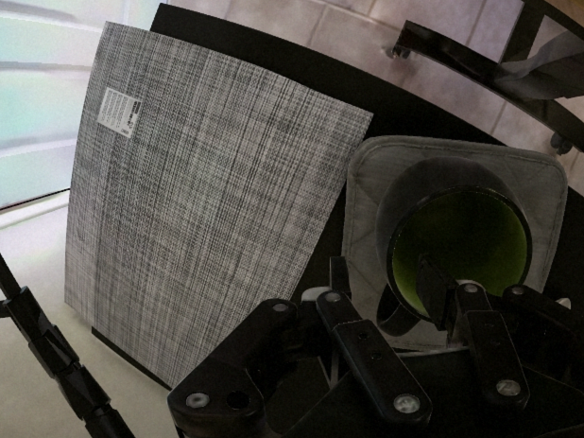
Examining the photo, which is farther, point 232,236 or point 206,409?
point 232,236

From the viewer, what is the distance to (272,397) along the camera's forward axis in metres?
0.40

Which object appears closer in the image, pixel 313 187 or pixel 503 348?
pixel 503 348

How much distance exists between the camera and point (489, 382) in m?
0.07

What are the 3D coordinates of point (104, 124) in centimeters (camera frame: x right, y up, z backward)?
(-22.4, 11.0, -35.5)

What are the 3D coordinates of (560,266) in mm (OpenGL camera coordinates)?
(262, -50, -261)

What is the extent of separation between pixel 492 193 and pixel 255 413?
0.513 feet

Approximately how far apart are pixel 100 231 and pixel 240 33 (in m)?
0.30

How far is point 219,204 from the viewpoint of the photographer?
1.117 ft

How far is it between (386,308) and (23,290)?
0.24 metres

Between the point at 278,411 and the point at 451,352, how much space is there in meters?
0.40

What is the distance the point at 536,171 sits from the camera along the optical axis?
241 millimetres

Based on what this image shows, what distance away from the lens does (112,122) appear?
0.35m

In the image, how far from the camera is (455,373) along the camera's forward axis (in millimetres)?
78

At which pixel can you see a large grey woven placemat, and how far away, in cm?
(201, 161), 33.2 cm

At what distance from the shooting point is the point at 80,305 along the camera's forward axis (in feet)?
1.54

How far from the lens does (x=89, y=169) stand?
15.06 inches

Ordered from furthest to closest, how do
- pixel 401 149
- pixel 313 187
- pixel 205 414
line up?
pixel 313 187 > pixel 401 149 > pixel 205 414
